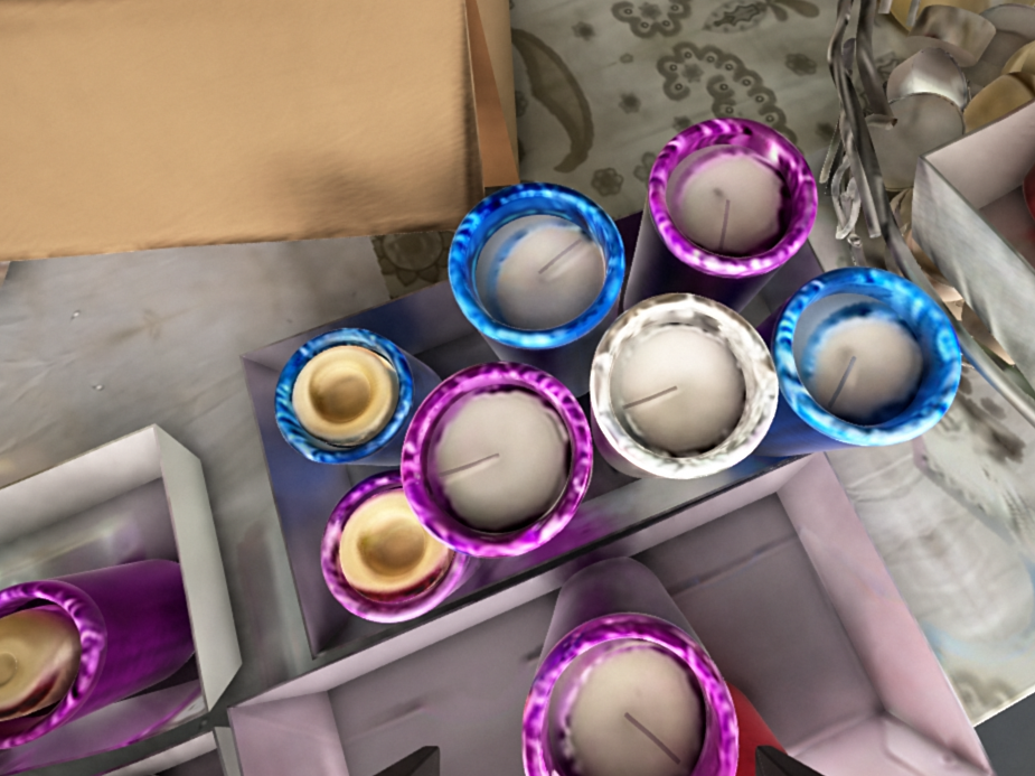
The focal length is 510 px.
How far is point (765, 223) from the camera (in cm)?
15.8
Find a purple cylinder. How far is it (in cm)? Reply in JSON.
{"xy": [615, 713], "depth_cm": 13.0}
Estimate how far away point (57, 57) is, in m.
0.154
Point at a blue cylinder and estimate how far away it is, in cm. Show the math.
Position in the image: (880, 370)
Opposite edges: (855, 266), (855, 447)
Size in pixels = 447 − 266 = 181 px
Real size ≈ 5.1 cm
Depth = focal length × real size ÷ size in pixels = 510 × 5.1 ÷ 181 = 14.4 cm
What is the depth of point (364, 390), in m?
0.198
